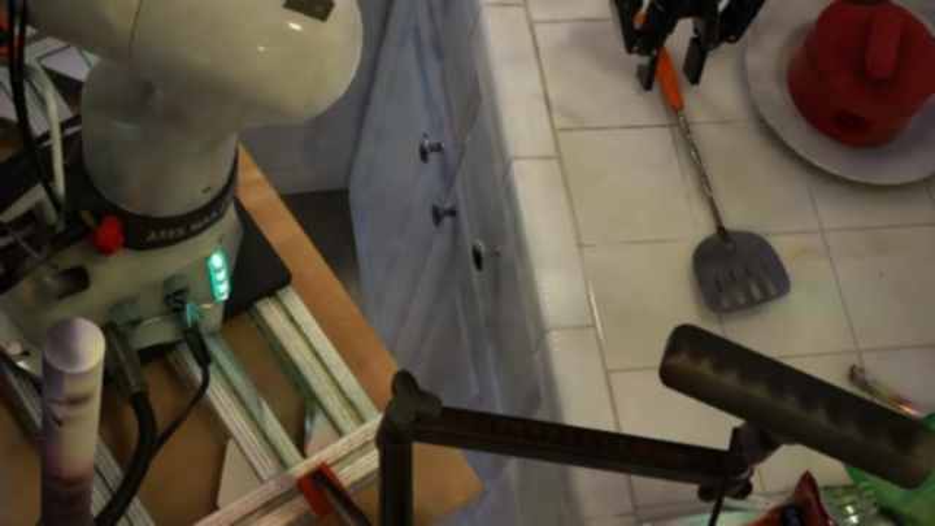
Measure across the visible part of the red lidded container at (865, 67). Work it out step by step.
Real size ~ 13.4 cm
Endpoints: (813, 128), (912, 13)
Apparent size = sqrt((912 - 813)**2 + (128 - 13)**2) = 152 px
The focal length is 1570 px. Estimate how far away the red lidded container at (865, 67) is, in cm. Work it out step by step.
Depth = focal length * real size / apparent size = 1570 * 13.4 / 152 = 138.4 cm
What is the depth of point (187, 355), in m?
1.260
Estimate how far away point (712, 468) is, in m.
1.033
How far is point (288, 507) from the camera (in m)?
1.217
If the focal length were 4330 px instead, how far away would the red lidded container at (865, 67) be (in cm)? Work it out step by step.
Depth = focal length * real size / apparent size = 4330 * 13.4 / 152 = 381.7 cm
